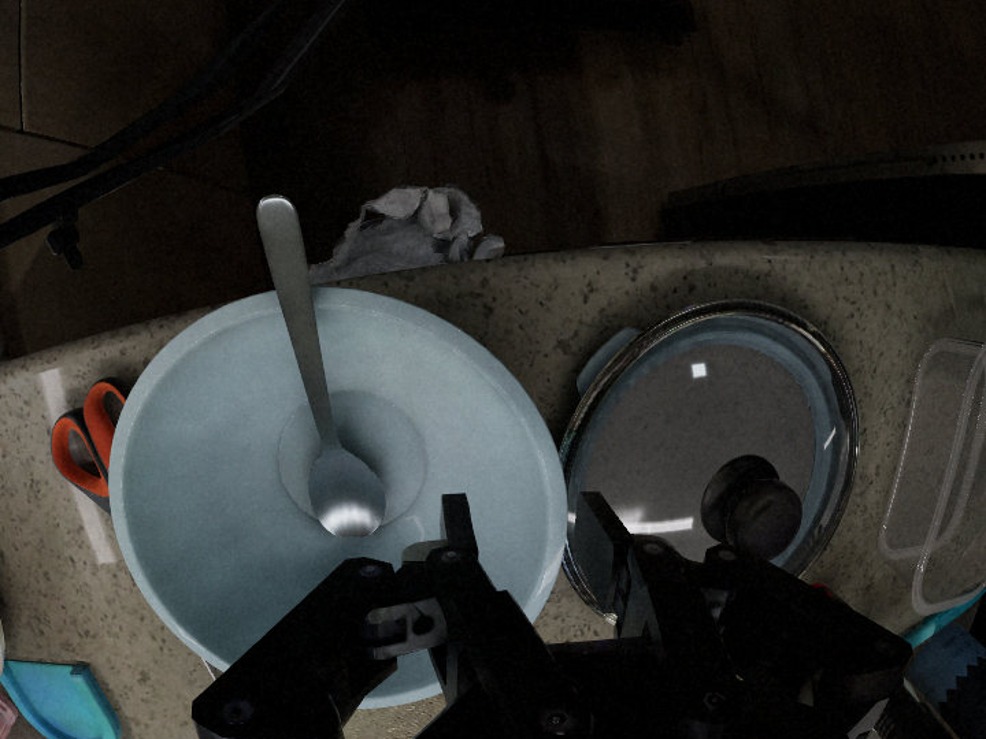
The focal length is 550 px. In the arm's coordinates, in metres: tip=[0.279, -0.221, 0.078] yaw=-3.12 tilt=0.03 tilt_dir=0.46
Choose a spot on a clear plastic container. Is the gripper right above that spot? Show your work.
Clear plastic container: pixel (957, 438)
Where the gripper would land: (495, 447)
Error right in the picture ≈ 0.280 m
Error up in the picture ≈ 0.010 m
Picture right, in the arm's axes = (cos(yaw), sin(yaw)) = (cos(-3.12), sin(-3.12)) = (-1.000, -0.022)
Picture up, in the arm's axes = (-sin(yaw), cos(yaw)) = (0.022, -1.000)
Move = error right × picture right + error up × picture up = 0.280 × (-1.000, -0.022) + 0.010 × (0.022, -1.000) = (-0.280, -0.016) m
Target = tip + move = (0.279, -0.221) + (-0.280, -0.016) = (-0.001, -0.237) m
Distance to move = √((-0.280)² + (-0.016)²) = 0.280 m
Lined up (within 0.02 m)? 0.280 ≥ 0.02, so no
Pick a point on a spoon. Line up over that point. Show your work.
Spoon: pixel (359, 502)
Where the gripper would land: (495, 447)
Error right in the picture ≈ -0.065 m
Error up in the picture ≈ -0.042 m
Picture right, in the arm's axes = (cos(yaw), sin(yaw)) = (cos(-3.12), sin(-3.12)) = (-1.000, -0.022)
Picture up, in the arm's axes = (-sin(yaw), cos(yaw)) = (0.022, -1.000)
Move = error right × picture right + error up × picture up = -0.065 × (-1.000, -0.022) + (-0.042) × (0.022, -1.000) = (0.064, 0.043) m
Target = tip + move = (0.279, -0.221) + (0.064, 0.043) = (0.343, -0.178) m
Distance to move = √(0.064² + 0.043²) = 0.077 m
Lined up already (within 0.02 m)? 0.077 ≥ 0.02, so no
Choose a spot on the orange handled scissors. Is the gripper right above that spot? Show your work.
Orange handled scissors: pixel (95, 419)
Where the gripper would land: (495, 447)
Error right in the picture ≈ -0.208 m
Error up in the picture ≈ 0.007 m
Picture right, in the arm's axes = (cos(yaw), sin(yaw)) = (cos(-3.12), sin(-3.12)) = (-1.000, -0.022)
Picture up, in the arm's axes = (-sin(yaw), cos(yaw)) = (0.022, -1.000)
Move = error right × picture right + error up × picture up = -0.208 × (-1.000, -0.022) + 0.007 × (0.022, -1.000) = (0.208, -0.002) m
Target = tip + move = (0.279, -0.221) + (0.208, -0.002) = (0.487, -0.223) m
Distance to move = √(0.208² + (-0.002)²) = 0.208 m
Lined up (within 0.02 m)? 0.208 ≥ 0.02, so no
